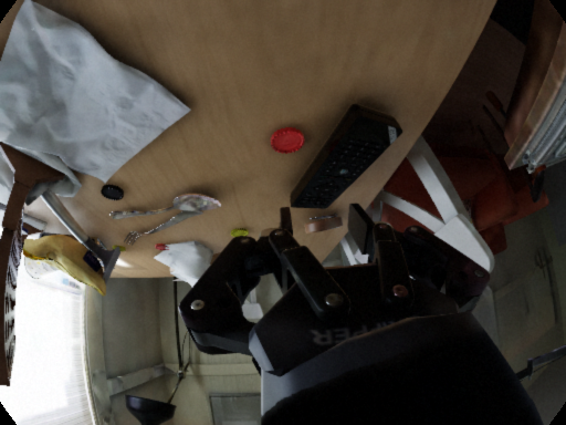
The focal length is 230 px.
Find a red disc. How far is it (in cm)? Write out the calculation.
Pixel: (283, 144)
Edge pixels: (271, 140), (304, 140)
Apparent size = 304 − 271 = 33 px
Real size ≈ 3.2 cm
Depth = focal length × real size ÷ apparent size = 230 × 3.2 ÷ 33 = 22.3 cm
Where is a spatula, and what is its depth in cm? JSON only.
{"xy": [80, 234], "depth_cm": 27.5}
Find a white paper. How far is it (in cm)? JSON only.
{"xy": [51, 100], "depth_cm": 10.2}
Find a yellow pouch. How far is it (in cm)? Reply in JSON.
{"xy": [76, 265], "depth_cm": 31.5}
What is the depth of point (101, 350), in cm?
63.8
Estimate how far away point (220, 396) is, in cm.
108.3
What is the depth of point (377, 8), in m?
0.103
